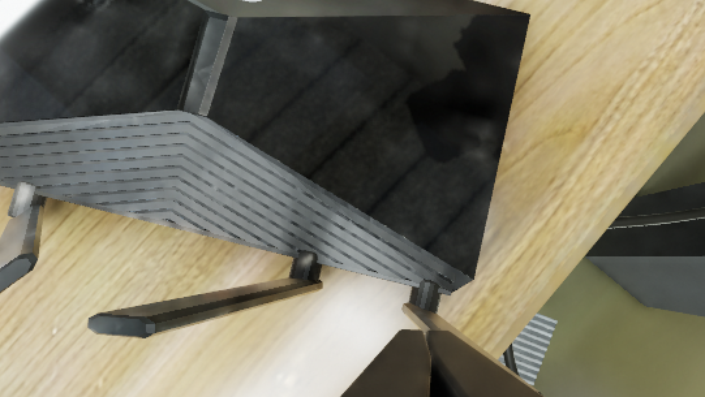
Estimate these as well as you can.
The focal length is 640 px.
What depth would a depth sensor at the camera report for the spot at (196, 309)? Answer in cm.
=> 16.6
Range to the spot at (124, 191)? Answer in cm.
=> 27.3
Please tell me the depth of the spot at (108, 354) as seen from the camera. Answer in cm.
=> 29.7
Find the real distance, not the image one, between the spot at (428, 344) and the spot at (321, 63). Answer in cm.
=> 19.2
